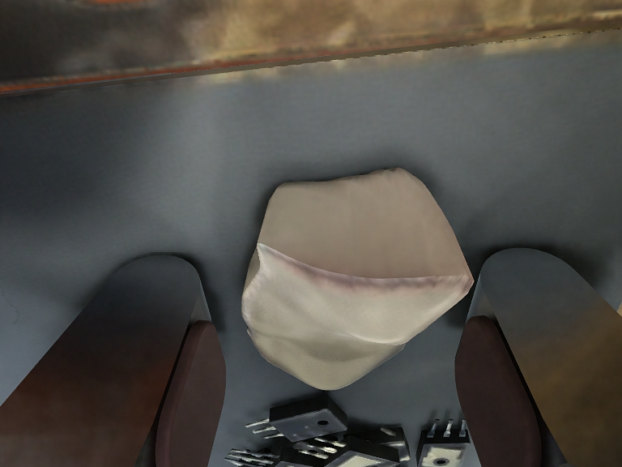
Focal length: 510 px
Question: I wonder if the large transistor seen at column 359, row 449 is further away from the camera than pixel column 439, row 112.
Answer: yes

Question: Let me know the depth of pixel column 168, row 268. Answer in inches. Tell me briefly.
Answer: Relative to the camera, pixel column 168, row 268 sits at a depth of 4.4 in.

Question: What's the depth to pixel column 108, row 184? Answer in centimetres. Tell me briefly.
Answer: Pixel column 108, row 184 appears at a camera distance of 10.1 cm.

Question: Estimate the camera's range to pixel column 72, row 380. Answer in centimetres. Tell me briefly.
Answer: The depth of pixel column 72, row 380 is 9.2 cm.

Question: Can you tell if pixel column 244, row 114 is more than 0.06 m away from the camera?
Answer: yes

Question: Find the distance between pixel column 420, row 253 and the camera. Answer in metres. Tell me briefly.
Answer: Along the camera's viewing axis, pixel column 420, row 253 is 0.076 m out.

